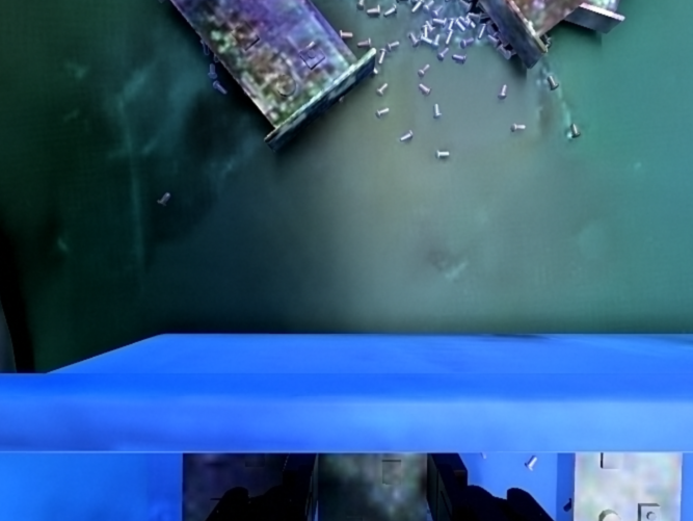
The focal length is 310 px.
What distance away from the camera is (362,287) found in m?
0.11

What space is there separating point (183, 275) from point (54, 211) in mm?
50

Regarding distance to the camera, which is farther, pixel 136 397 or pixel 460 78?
pixel 460 78

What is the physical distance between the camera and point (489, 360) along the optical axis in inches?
3.04

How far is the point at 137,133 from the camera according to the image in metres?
0.11

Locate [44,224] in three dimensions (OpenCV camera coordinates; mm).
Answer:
(-106, -13, 113)

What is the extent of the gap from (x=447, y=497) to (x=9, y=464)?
98 mm

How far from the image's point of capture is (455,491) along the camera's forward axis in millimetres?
79

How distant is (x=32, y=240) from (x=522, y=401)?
154 millimetres

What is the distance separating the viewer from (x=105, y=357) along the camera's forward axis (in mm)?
82

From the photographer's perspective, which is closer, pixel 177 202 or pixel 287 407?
pixel 287 407

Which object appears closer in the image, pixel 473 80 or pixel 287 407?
pixel 287 407

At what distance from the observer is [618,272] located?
0.355 ft

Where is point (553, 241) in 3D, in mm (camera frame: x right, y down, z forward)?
(73, -7, 108)

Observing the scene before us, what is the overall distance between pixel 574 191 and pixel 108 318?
0.560ft

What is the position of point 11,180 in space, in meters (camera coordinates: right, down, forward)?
(-0.117, -0.028, 0.112)

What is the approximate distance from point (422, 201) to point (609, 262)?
70 millimetres

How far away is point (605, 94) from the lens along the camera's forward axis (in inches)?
4.16

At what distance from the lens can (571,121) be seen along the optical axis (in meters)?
0.11

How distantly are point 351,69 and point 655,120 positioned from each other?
0.352 ft

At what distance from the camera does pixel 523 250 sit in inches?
4.28
